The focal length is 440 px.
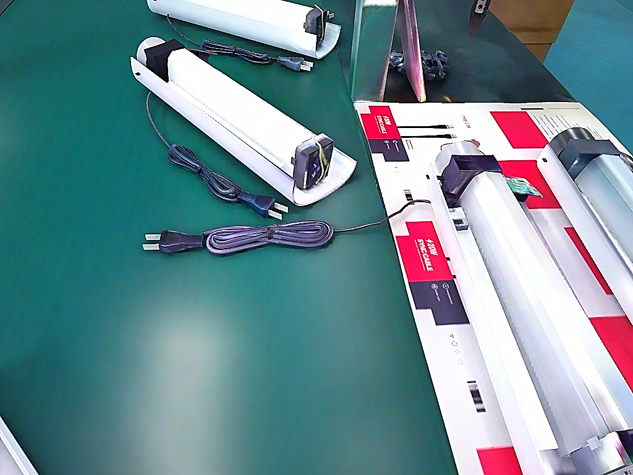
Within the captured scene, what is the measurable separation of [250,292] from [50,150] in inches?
12.95

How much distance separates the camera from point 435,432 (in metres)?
0.332

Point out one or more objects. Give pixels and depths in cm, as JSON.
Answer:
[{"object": "bundled power cable", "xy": [191, 162], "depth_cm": 50.8}]

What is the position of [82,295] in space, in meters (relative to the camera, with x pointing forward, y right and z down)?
(0.397, -0.212, 0.053)

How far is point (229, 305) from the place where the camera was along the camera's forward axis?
0.397 meters

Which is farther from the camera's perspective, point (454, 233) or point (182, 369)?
point (454, 233)

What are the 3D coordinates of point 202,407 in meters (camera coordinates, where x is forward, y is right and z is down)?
(0.336, -0.087, 0.130)

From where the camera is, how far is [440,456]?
32.0 centimetres

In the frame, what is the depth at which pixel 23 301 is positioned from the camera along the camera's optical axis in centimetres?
39.0

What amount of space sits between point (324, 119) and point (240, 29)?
25.2 cm

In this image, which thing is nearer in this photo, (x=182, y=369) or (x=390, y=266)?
(x=182, y=369)

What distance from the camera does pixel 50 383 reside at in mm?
342

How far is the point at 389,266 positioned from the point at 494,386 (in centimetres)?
14.9

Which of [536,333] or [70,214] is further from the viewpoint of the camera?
[70,214]

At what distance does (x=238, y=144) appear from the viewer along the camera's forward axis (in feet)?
1.582

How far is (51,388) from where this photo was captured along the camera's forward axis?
339 mm

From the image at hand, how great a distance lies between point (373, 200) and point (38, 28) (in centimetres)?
67.5

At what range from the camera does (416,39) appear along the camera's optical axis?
22.27 inches
